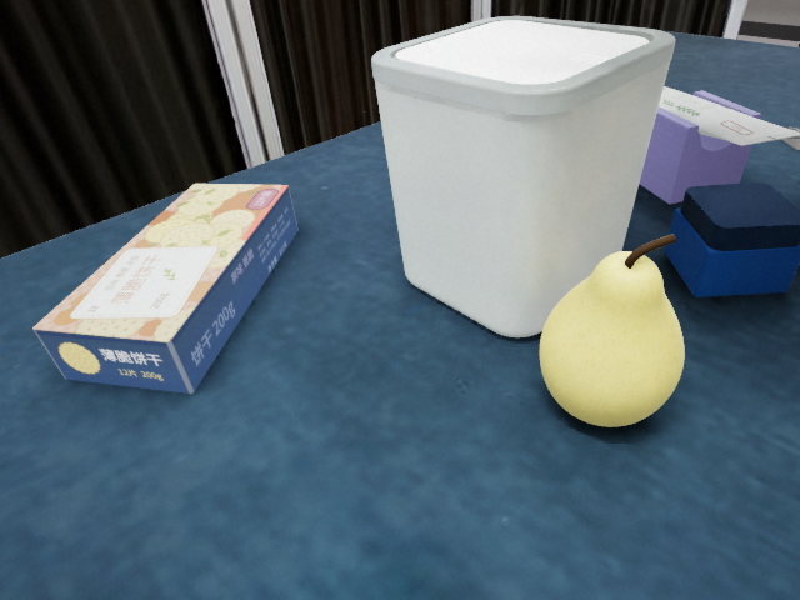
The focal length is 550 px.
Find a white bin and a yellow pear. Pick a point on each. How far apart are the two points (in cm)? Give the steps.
White bin: pixel (526, 226), depth ≈ 30.7 cm
Yellow pear: pixel (608, 321), depth ≈ 25.9 cm
Gap across the image ≈ 5.8 cm
Depth gap = 30.7 − 25.9 = 4.8 cm
Straight-line distance = √(gap across the image² + depth gap²) = √(5.8² + 4.8²) = 7.5 cm
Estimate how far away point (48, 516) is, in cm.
29.0
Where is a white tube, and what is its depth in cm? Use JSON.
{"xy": [735, 123], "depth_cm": 44.0}
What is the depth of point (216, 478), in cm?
30.1
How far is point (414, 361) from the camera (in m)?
0.36
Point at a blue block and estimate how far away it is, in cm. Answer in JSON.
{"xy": [723, 251], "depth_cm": 36.6}
